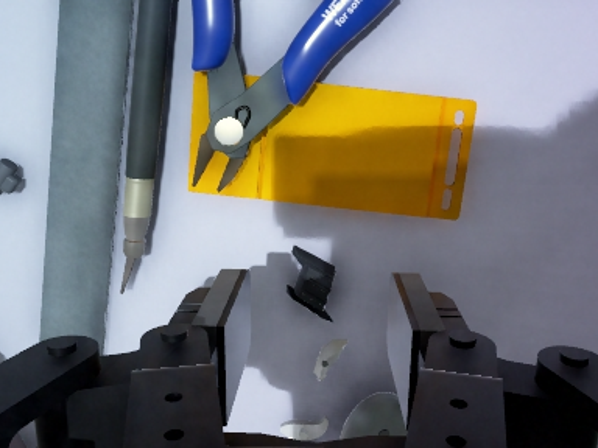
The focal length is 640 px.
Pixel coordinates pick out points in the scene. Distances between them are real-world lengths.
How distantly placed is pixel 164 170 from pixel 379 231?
0.227 ft

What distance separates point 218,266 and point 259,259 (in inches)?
0.52

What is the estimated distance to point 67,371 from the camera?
10.6 centimetres

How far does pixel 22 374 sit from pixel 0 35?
126mm

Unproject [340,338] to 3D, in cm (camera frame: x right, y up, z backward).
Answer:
(1.4, -3.7, -21.0)

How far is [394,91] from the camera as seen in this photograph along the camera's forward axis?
0.190m

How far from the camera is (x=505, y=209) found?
7.76 inches

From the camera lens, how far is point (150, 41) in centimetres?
18.1

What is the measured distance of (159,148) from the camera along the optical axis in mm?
198

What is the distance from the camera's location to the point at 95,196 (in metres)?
0.199

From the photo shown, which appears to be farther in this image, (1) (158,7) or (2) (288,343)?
(2) (288,343)

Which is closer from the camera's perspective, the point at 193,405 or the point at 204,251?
the point at 193,405

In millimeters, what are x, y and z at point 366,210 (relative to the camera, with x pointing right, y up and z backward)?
(21, 4, -197)

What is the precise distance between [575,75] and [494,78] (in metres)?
0.024

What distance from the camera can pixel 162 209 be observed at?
20.2cm

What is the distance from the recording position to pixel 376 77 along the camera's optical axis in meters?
0.189
